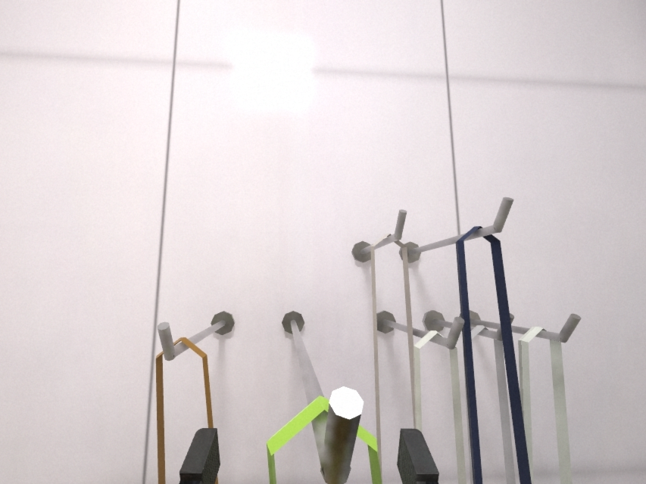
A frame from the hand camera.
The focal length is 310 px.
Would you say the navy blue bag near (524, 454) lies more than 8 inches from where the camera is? Yes
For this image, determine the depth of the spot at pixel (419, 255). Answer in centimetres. Around 45.9 centimetres
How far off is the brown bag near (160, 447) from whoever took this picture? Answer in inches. Around 9.0 inches
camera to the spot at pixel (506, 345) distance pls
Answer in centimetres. Around 29.3 centimetres
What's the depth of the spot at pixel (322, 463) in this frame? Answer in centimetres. Around 8.1 centimetres
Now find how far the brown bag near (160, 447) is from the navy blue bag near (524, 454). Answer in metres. Around 0.303 metres
